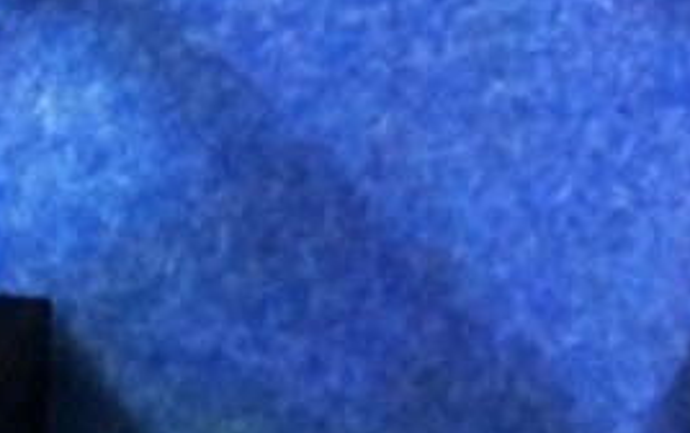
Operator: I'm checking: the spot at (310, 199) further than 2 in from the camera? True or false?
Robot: True
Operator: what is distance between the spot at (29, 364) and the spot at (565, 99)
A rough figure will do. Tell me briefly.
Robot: I get 2 in.
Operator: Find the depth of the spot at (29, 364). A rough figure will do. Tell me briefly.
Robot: Approximately 3 in.
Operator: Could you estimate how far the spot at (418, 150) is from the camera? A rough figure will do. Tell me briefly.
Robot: It's about 4 in away.
